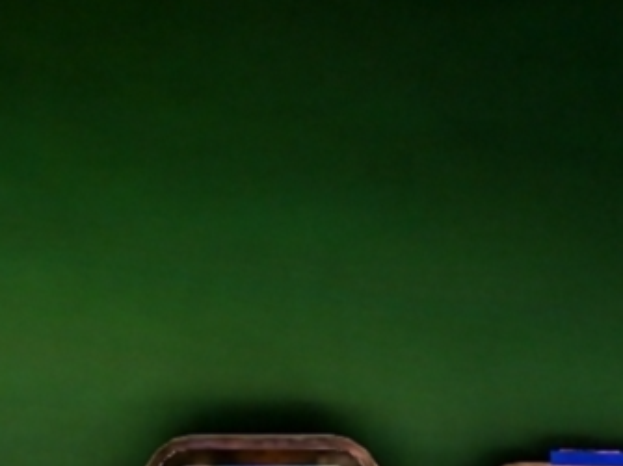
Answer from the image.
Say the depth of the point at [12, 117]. 0.140 meters
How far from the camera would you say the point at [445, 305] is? 0.141 meters
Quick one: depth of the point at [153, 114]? 0.143 meters
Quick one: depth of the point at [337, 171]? 0.145 meters
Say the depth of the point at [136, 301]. 0.136 meters
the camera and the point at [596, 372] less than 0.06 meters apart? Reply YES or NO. NO
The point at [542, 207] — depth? 0.147 meters
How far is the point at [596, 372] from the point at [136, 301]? 0.090 meters
